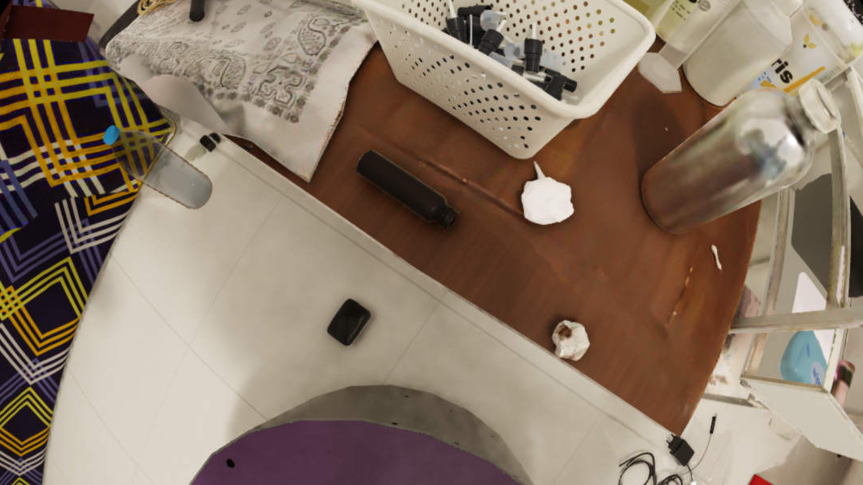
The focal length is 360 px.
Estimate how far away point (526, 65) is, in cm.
27.0
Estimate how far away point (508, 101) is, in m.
0.21
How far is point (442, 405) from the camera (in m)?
0.54
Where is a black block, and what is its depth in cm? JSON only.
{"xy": [343, 325], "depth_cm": 63.4}
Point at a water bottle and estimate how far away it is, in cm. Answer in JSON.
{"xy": [151, 167], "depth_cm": 48.3}
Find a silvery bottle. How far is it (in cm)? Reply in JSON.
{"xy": [740, 173], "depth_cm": 16.2}
